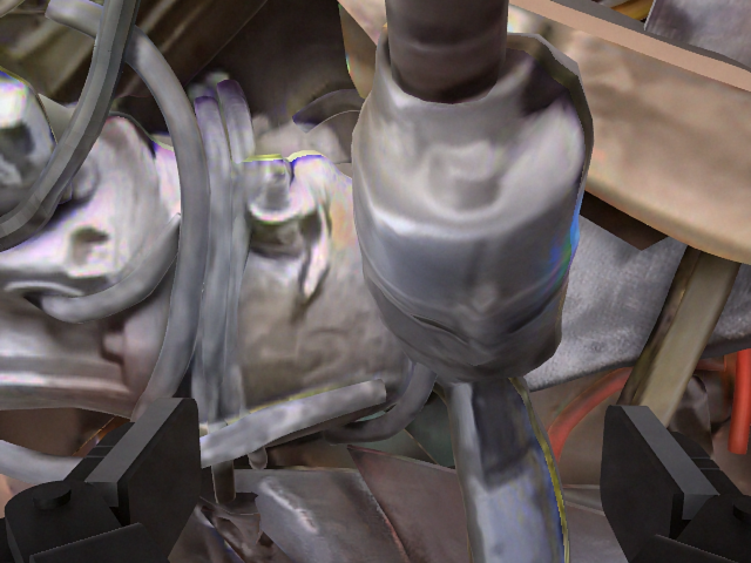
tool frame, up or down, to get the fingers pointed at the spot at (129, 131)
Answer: up
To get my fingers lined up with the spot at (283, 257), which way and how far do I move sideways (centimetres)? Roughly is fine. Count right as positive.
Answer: -4
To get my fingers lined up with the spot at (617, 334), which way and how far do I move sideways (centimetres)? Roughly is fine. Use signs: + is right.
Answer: 8
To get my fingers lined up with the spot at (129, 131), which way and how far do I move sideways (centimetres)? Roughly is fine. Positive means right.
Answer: -9
